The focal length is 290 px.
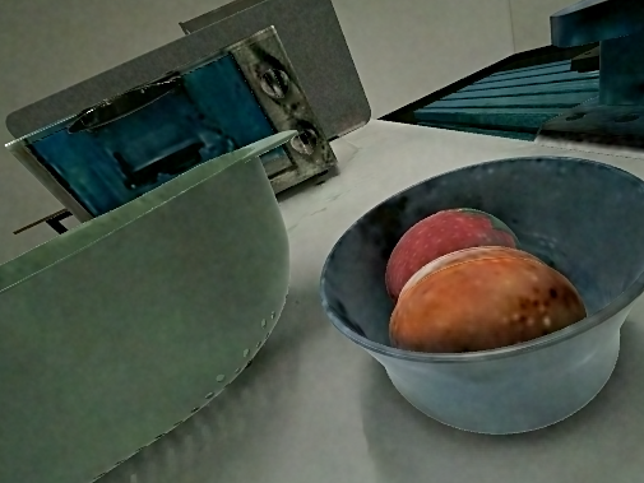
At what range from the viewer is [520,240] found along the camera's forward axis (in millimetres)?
129

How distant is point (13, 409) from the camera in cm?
11.4

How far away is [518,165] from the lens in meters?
0.116

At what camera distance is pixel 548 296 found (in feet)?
0.194

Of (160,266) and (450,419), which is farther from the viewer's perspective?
(160,266)

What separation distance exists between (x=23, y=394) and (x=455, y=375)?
0.442 feet

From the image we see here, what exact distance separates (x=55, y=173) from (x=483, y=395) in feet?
1.883

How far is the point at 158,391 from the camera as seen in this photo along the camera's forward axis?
0.428ft

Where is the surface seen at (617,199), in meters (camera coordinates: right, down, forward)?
(0.098, -0.014, 0.076)

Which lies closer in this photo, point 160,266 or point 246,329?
point 160,266

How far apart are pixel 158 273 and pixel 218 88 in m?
0.396

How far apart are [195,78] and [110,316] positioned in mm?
412

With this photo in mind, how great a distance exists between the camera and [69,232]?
10.20 inches

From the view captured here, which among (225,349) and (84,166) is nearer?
(225,349)

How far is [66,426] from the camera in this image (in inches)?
4.81

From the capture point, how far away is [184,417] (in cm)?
14.9

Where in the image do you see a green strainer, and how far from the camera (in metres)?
[5, 374], 0.109 metres

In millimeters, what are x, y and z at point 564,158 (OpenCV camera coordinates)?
(98, -33, 98)
